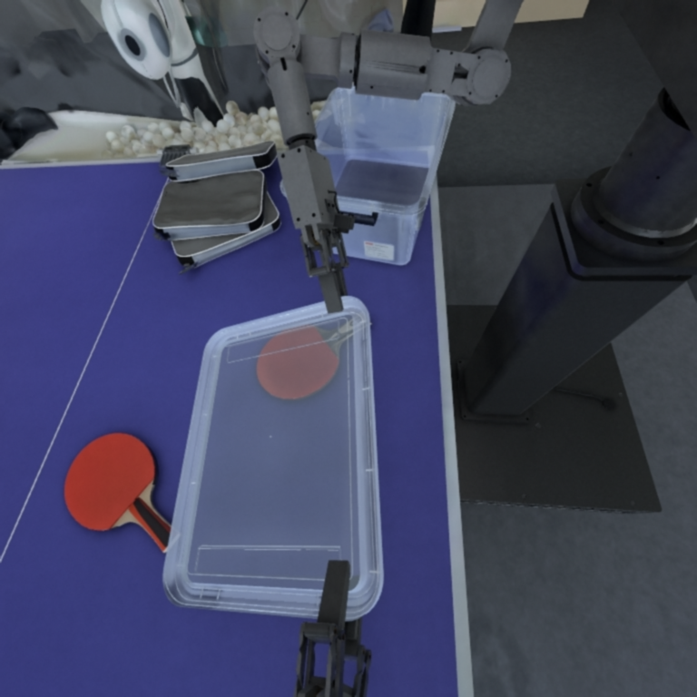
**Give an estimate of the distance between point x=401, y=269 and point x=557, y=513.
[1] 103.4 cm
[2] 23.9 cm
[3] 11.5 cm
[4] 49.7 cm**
1

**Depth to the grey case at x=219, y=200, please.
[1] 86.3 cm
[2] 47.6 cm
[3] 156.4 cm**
1

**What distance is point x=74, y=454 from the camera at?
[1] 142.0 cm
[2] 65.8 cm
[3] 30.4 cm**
2

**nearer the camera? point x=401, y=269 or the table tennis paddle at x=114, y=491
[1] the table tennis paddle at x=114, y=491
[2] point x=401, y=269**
1

